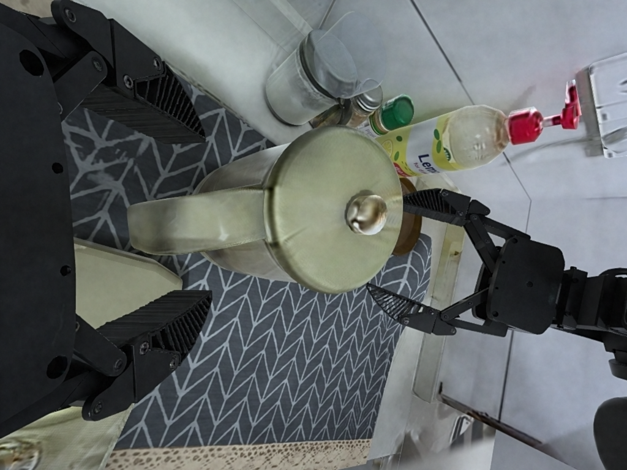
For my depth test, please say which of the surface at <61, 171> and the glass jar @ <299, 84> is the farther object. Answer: The glass jar @ <299, 84>
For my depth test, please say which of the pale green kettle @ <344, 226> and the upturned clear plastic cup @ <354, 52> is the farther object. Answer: The upturned clear plastic cup
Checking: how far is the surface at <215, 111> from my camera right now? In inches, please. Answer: Around 12.4 in
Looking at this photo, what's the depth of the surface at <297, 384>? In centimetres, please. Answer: Around 41.0 cm
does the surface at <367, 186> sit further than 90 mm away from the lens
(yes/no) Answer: Yes
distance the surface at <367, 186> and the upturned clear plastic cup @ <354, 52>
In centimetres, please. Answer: Around 14.6 cm
